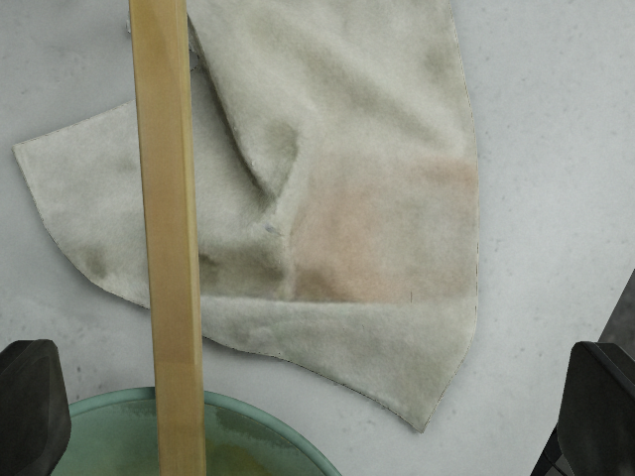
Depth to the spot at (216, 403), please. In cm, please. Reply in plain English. About 18.0 cm.
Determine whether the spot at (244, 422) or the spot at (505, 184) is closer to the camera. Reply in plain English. the spot at (244, 422)
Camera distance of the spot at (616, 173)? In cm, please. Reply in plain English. Depth: 30.8 cm.
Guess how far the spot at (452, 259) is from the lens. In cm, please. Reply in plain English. Looks like 28.4 cm.
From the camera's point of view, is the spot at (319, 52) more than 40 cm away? No.
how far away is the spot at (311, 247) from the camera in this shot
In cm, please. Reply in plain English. It's roughly 26.8 cm from the lens.
